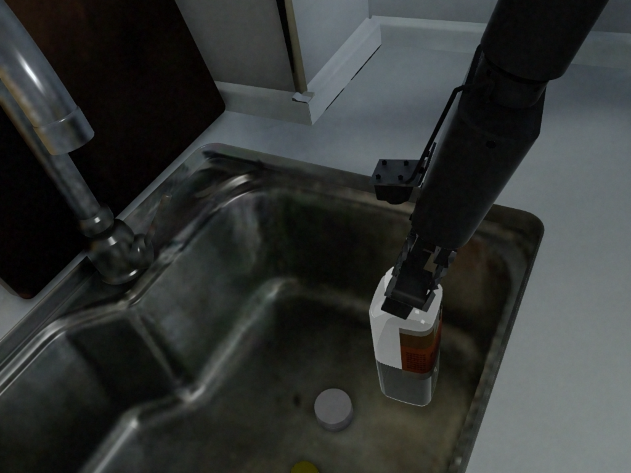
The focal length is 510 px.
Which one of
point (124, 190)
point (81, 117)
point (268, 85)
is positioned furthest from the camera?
point (268, 85)

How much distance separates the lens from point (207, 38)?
1.999 ft

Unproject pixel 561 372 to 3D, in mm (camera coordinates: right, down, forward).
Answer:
(170, 94, 355)

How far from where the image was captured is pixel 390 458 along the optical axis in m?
0.52

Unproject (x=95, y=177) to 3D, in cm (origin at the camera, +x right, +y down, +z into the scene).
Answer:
(-21.9, -5.9, 50.9)

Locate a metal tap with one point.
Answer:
[118,263]

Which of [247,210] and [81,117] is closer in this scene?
[81,117]

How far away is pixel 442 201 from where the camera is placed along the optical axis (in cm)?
30.1

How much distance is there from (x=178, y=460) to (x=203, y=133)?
0.38 m

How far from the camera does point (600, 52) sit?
0.60m

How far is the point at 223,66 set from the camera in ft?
2.06

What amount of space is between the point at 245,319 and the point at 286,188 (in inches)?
7.30

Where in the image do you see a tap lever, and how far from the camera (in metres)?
(166, 196), 0.470 metres

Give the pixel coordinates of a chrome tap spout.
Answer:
(39, 96)

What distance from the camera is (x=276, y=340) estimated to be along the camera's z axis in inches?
25.16

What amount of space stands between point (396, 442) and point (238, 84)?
453 mm

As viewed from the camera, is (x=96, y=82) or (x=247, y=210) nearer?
(x=96, y=82)

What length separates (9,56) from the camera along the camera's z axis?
0.775 feet

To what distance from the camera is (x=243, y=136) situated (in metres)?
0.62

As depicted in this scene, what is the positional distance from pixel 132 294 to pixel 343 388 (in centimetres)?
25.4
